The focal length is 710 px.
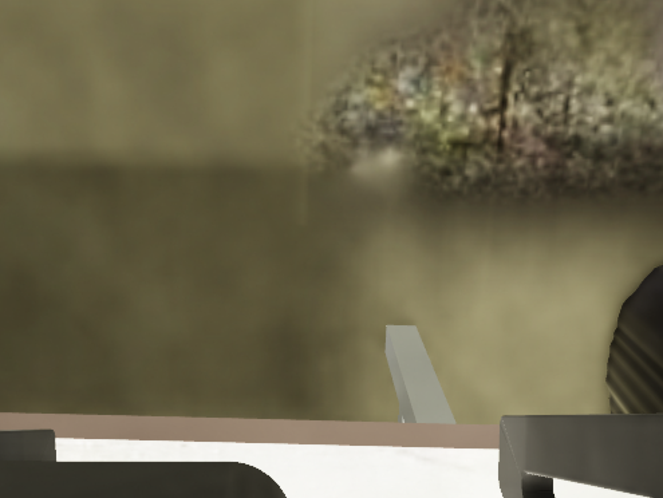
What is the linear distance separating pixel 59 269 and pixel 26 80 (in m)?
0.313

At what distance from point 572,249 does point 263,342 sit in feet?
1.787

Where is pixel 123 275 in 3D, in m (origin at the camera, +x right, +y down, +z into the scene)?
(-0.351, 0.044, 1.189)

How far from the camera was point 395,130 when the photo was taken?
1143mm

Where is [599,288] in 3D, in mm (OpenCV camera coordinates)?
(453, 66, 1228)

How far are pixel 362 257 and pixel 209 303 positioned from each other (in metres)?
0.271

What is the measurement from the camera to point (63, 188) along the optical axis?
1146mm

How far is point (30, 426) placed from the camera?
439 mm

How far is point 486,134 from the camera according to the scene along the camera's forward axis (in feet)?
3.775

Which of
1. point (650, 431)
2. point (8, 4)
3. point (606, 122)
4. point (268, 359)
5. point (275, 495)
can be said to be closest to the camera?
point (275, 495)

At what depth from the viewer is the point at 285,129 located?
3.724ft

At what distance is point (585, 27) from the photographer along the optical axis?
111.2cm

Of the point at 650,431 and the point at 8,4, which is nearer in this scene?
the point at 650,431

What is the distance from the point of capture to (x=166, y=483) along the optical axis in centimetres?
6.3

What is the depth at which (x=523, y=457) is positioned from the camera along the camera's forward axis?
130 millimetres

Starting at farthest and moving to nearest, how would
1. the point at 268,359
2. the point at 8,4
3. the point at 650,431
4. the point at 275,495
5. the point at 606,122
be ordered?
the point at 268,359
the point at 606,122
the point at 8,4
the point at 650,431
the point at 275,495

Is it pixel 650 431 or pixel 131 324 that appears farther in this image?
pixel 131 324

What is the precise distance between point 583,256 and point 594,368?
0.207m

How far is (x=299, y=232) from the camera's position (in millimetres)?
1181

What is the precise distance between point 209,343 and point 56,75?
506 mm

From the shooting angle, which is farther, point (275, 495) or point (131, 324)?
point (131, 324)

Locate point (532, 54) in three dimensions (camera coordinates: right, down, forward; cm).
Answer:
(31.3, -30.5, 112.0)

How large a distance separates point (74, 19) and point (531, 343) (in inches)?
36.26
